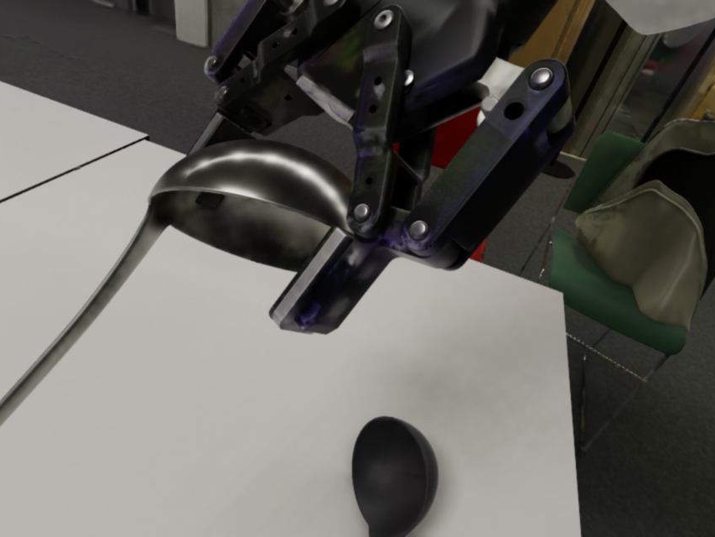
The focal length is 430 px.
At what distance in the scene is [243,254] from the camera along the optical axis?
0.685ft

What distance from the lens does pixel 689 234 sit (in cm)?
106.8

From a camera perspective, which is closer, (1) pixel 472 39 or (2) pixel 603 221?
(1) pixel 472 39

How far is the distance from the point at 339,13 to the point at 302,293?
0.09m

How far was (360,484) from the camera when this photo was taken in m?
0.38

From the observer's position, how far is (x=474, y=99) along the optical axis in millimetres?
135

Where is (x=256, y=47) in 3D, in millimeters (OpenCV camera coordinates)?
(-42, -92, 181)

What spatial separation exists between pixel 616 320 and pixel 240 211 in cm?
114.9

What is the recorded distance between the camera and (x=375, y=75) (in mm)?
128

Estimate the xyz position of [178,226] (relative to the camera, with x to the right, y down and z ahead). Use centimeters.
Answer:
(-7.6, -1.8, 18.4)

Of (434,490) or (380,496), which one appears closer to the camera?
(434,490)

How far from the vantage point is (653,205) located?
1.12m

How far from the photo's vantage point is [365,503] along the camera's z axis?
1.192 feet

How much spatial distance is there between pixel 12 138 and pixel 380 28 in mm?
795

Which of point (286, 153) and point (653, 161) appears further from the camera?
point (653, 161)

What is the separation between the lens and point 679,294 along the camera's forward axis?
1.06 meters

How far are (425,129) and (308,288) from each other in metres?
0.07
